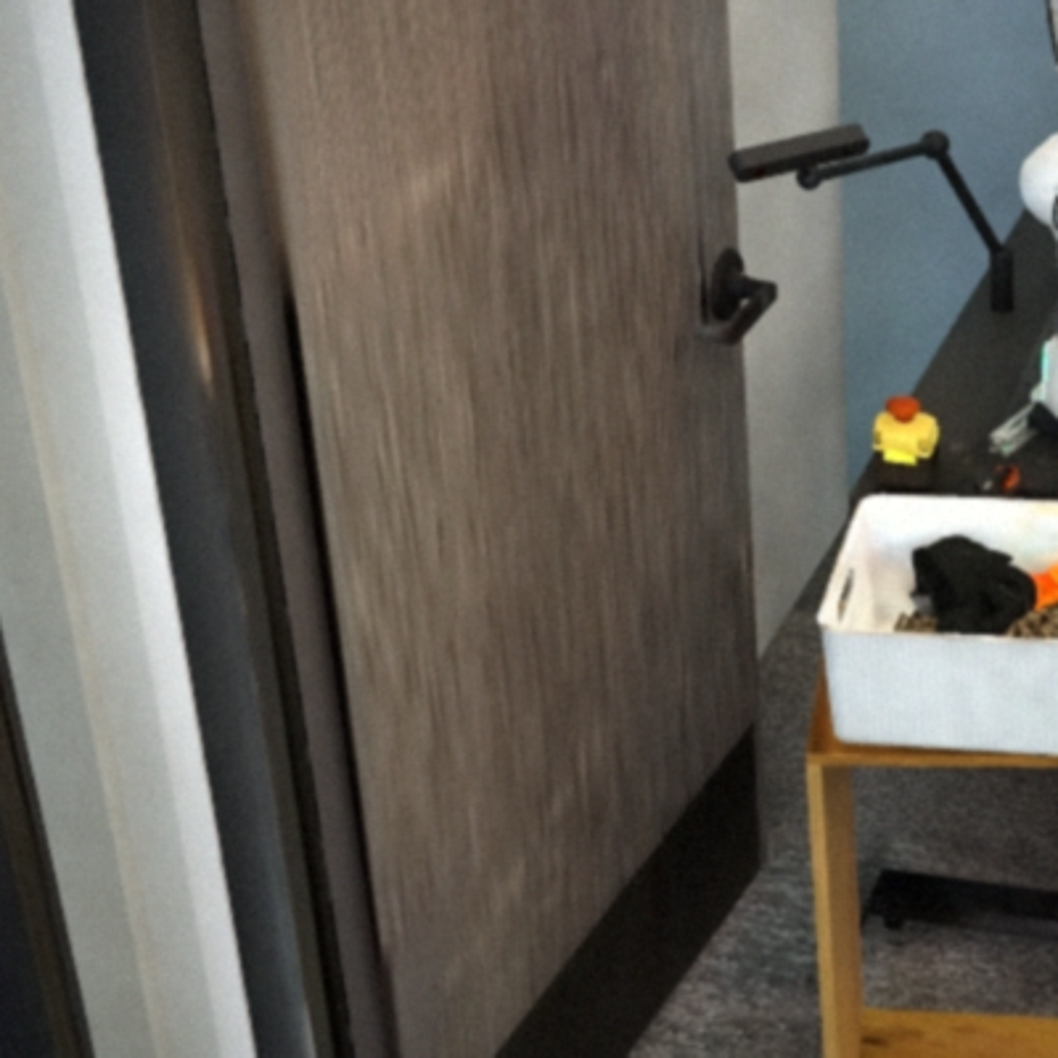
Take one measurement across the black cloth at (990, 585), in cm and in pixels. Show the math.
Actual span ~ 14.1 cm
Opposite edges: (915, 585), (1036, 585)
Apparent span = 1036 - 915 = 121 px
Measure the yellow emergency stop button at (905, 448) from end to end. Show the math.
Actual span ~ 11.1 cm
Opposite edges: (905, 396), (905, 486)
Apparent span = 486 - 396 = 90 px
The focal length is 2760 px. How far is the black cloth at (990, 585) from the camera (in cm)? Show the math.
Distance = focal length * actual span / apparent span = 2760 * 14.1 / 121 = 321.6 cm
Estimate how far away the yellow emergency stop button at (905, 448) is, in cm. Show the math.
Distance = focal length * actual span / apparent span = 2760 * 11.1 / 90 = 340.4 cm
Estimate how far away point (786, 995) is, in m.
3.713
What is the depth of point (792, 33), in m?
4.105
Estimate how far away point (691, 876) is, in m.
3.690
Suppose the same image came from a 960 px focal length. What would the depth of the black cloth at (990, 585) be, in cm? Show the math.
Distance = focal length * actual span / apparent span = 960 * 14.1 / 121 = 111.9 cm
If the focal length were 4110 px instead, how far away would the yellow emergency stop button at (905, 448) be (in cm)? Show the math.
Distance = focal length * actual span / apparent span = 4110 * 11.1 / 90 = 506.9 cm
